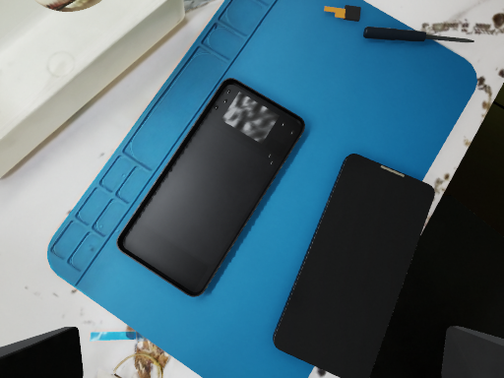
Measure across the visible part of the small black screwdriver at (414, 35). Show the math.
True size ~ 8.5 cm
Opposite edges: (363, 32), (471, 39)
Size in the image = sqrt((471 - 363)**2 + (39 - 32)**2) = 108 px
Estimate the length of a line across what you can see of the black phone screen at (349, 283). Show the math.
True size ~ 14.7 cm
Opposite edges: (316, 367), (396, 170)
Size in the image = sqrt((396 - 316)**2 + (367 - 170)**2) = 213 px
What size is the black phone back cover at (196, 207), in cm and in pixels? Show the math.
True size ~ 15.4 cm
Opposite edges: (154, 273), (268, 98)
Size in the image = sqrt((268 - 154)**2 + (273 - 98)**2) = 209 px
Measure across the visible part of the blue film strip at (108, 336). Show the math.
True size ~ 3.2 cm
Opposite edges: (89, 336), (135, 336)
Size in the image = 135 - 89 = 46 px
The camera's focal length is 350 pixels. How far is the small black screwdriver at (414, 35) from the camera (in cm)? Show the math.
Distance = focal length * true size / size in the image = 350 * 8.5 / 108 = 27.5 cm
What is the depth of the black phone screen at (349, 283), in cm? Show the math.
Distance = focal length * true size / size in the image = 350 * 14.7 / 213 = 24.2 cm
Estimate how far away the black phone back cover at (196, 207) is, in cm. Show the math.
Distance = focal length * true size / size in the image = 350 * 15.4 / 209 = 25.8 cm
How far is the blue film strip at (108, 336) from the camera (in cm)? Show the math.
Distance = focal length * true size / size in the image = 350 * 3.2 / 46 = 24.3 cm
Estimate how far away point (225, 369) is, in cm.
24.2
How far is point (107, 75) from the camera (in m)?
0.262
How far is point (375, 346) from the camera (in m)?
0.238
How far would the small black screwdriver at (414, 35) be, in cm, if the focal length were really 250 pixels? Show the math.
Distance = focal length * true size / size in the image = 250 * 8.5 / 108 = 19.7 cm
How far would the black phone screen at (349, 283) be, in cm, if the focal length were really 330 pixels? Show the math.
Distance = focal length * true size / size in the image = 330 * 14.7 / 213 = 22.8 cm
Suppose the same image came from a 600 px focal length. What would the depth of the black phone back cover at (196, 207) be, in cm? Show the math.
Distance = focal length * true size / size in the image = 600 * 15.4 / 209 = 44.2 cm
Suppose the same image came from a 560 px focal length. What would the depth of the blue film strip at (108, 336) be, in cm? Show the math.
Distance = focal length * true size / size in the image = 560 * 3.2 / 46 = 39.0 cm
